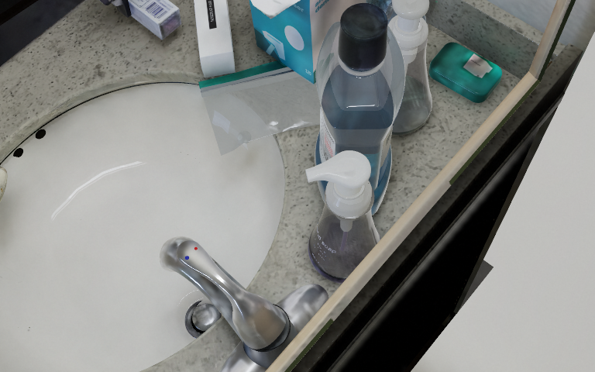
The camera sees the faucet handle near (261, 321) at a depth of 69.8cm.
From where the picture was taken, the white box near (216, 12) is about 94.0cm away.
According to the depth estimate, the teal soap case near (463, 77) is 91.3cm from the camera.
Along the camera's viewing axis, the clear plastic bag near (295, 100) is 91.9cm out.
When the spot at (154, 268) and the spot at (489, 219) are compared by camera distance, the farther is the spot at (489, 219).
